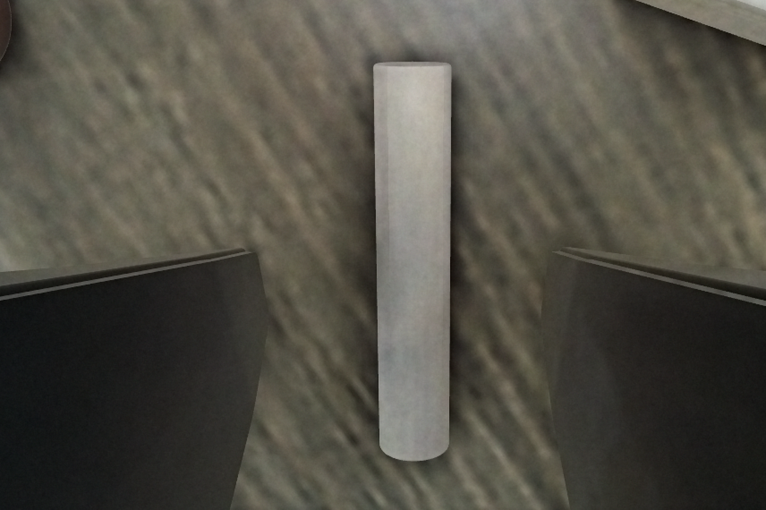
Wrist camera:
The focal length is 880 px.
**Question:** How long do you think the wooden dowel at <404, 144> is, in cm? Answer in JSON.
**Answer:** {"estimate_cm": 4.8}

